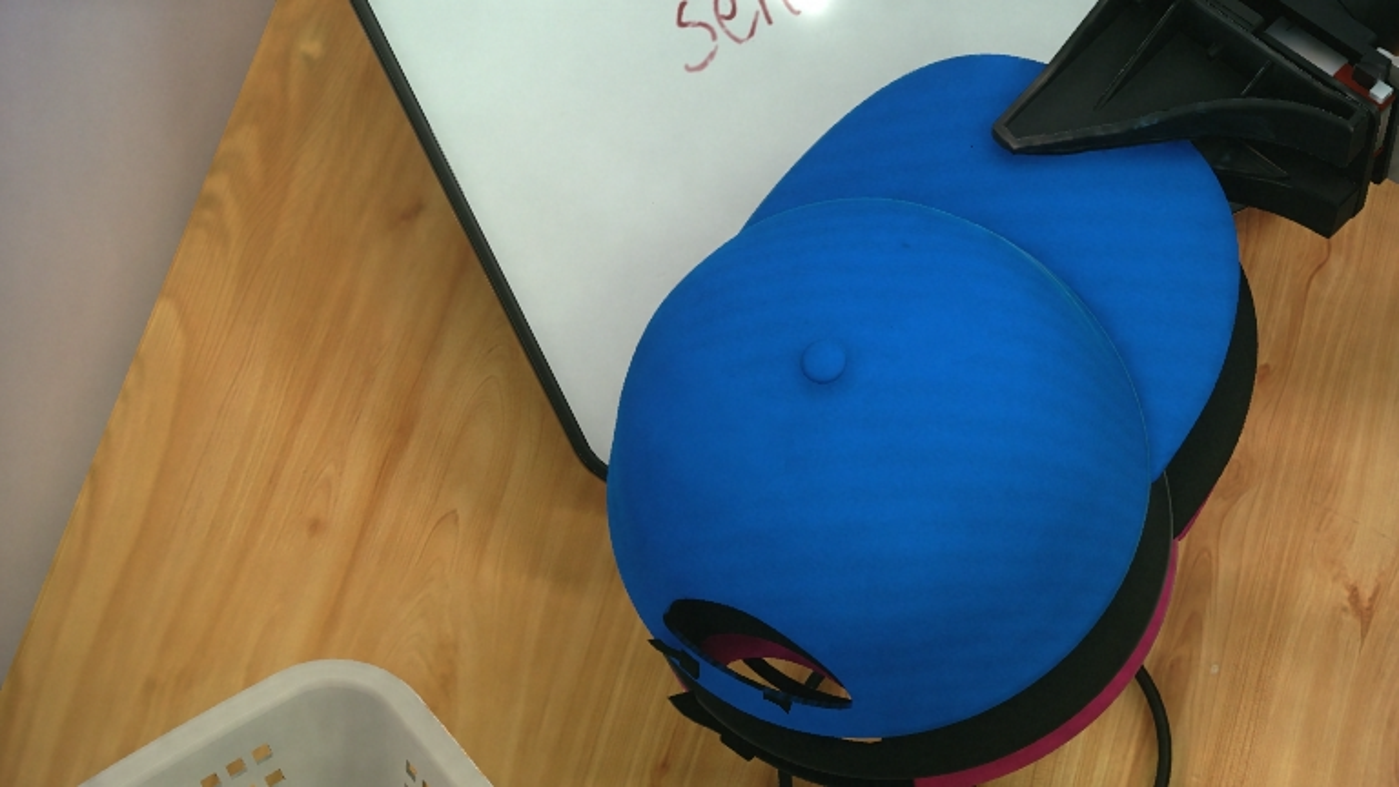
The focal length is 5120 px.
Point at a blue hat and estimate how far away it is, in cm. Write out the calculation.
Pixel: (884, 328)
Endpoints: (753, 715), (1034, 155)
Size in pixels = sqrt((1034 - 753)^2 + (715 - 155)^2) = 627 px
True size: about 21.3 cm
Distance from the camera = focal length * true size / size in pixels = 5120 * 21.3 / 627 = 173.9 cm
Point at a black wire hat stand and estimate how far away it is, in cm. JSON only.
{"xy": [1152, 693], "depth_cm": 189.4}
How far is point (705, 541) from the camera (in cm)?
162.8
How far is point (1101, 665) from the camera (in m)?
1.690
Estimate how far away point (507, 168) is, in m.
1.925
